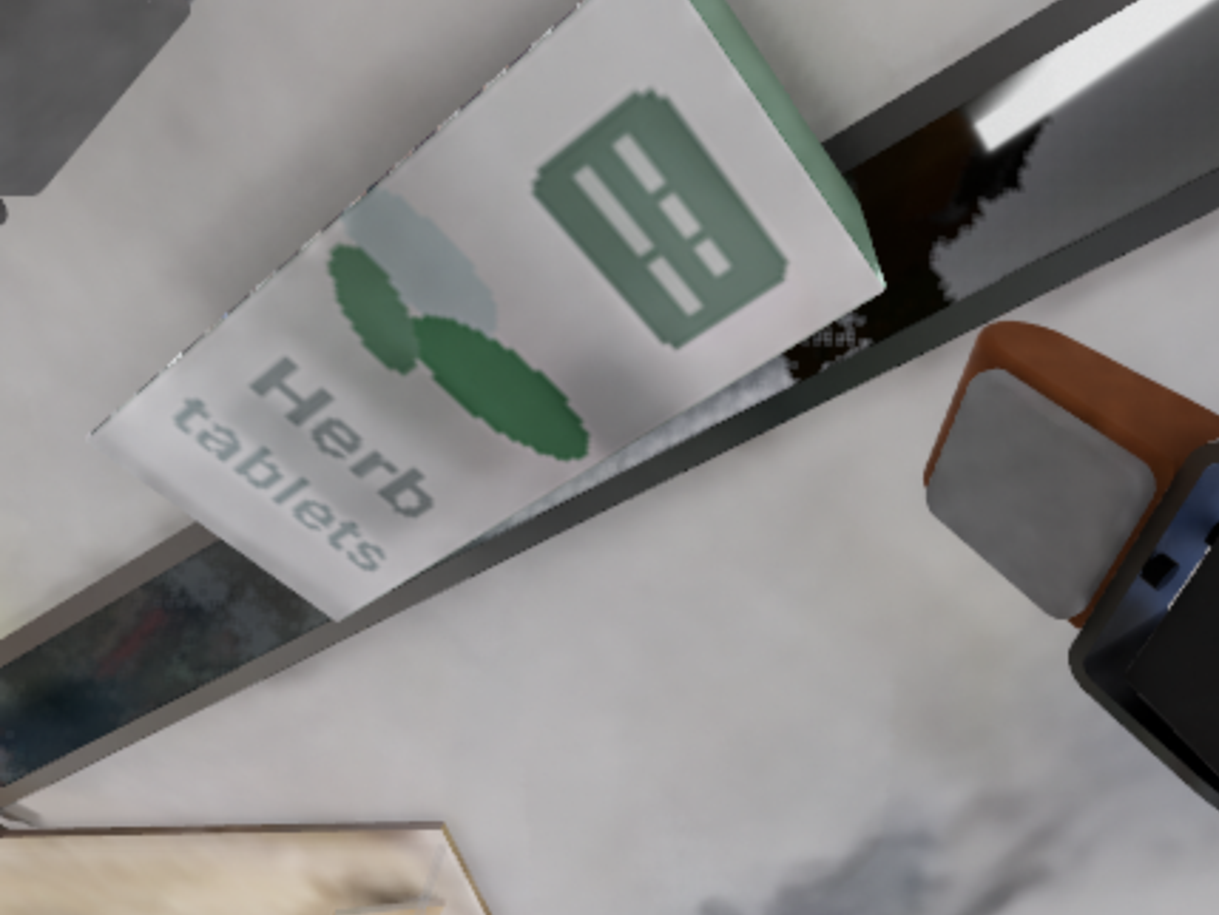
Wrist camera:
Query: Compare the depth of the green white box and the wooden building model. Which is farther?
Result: The wooden building model.
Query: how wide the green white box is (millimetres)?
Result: 57 millimetres.
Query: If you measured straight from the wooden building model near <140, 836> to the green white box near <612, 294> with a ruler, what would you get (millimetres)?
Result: 295 millimetres.
